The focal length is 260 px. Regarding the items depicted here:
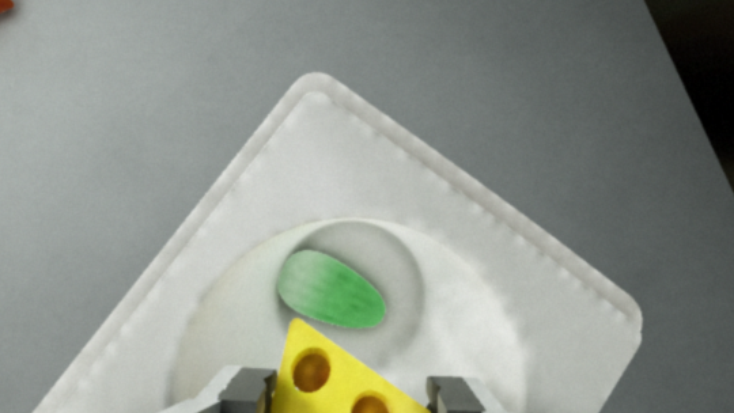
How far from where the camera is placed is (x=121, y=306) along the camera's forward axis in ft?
0.276

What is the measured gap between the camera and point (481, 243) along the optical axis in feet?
0.266

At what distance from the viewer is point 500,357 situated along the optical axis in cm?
9.3

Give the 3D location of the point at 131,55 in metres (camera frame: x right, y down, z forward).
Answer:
(-0.192, -0.123, 0.201)

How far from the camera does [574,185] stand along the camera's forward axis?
220 millimetres

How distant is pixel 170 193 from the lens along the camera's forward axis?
0.200 m

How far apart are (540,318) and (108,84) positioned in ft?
1.032

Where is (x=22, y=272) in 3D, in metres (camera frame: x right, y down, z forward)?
(-0.262, 0.049, 0.192)

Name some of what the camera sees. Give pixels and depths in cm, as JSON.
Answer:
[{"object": "green toy vegetable", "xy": [321, 291], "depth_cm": 16.5}]

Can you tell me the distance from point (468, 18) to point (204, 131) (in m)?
0.238

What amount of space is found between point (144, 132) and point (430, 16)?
25.2 cm

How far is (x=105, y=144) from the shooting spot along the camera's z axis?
0.198 m

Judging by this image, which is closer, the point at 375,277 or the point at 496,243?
the point at 496,243

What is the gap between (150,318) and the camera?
7.5cm

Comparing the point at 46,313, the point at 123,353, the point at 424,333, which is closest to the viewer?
the point at 123,353

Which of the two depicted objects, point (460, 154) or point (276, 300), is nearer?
point (276, 300)

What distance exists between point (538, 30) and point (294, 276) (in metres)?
0.279

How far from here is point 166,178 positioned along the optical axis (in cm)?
20.0
